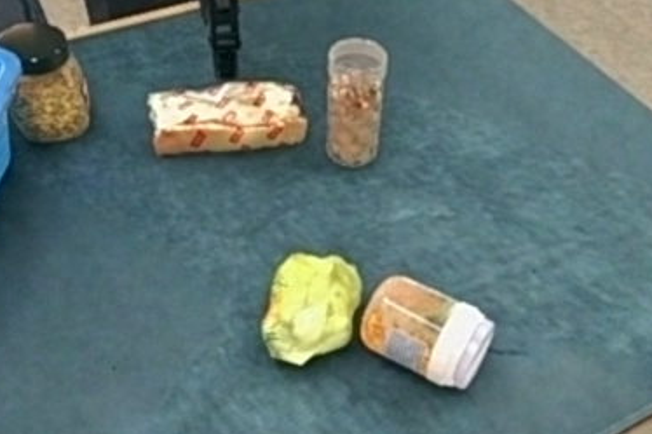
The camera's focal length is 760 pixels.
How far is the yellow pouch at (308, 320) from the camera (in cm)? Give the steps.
Real size ≈ 9.3 cm
Edge pixels: (297, 364), (324, 258)
Size in pixels = sqrt((324 - 297)^2 + (364 - 258)^2) = 109 px
Distance = focal length * real size / size in pixels = 760 * 9.3 / 109 = 64.8 cm
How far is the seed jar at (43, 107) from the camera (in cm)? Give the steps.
Real size ≈ 7.6 cm
Edge pixels: (15, 121), (87, 88)
Size in pixels = sqrt((87 - 15)^2 + (121 - 88)^2) = 79 px
Distance = focal length * real size / size in pixels = 760 * 7.6 / 79 = 73.1 cm
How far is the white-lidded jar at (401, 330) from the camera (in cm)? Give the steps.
Real size ≈ 6.4 cm
Edge pixels: (388, 357), (423, 286)
Size in pixels = sqrt((423 - 388)^2 + (357 - 286)^2) = 79 px
Distance = focal length * real size / size in pixels = 760 * 6.4 / 79 = 61.6 cm
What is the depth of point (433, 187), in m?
0.778
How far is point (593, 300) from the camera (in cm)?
69.6
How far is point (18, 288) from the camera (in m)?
0.659
